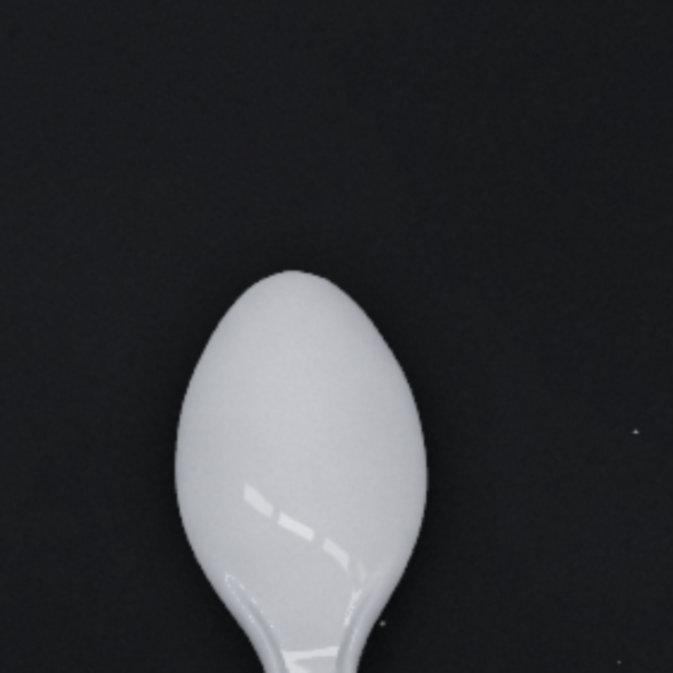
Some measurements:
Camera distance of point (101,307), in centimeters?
About 23.5 cm.

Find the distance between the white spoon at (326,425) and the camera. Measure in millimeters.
I'd say 213 mm.

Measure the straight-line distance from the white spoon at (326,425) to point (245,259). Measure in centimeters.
Somewhere around 3.5 cm.

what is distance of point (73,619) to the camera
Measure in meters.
Close to 0.214 m.

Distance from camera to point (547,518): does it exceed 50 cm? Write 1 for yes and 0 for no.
0

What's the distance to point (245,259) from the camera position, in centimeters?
Looks like 23.9 cm.

